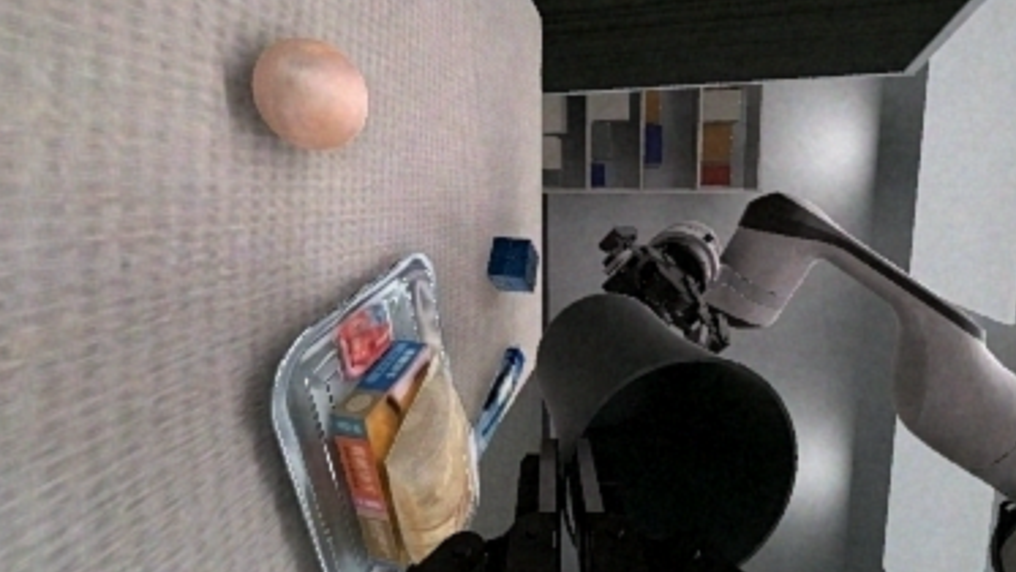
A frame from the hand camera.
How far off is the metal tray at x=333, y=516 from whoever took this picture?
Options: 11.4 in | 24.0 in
11.4 in

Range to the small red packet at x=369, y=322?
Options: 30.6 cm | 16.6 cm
30.6 cm

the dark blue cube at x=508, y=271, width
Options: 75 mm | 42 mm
75 mm

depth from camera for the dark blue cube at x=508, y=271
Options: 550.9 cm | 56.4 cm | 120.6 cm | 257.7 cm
56.4 cm

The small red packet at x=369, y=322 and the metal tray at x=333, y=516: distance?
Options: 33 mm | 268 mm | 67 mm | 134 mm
134 mm

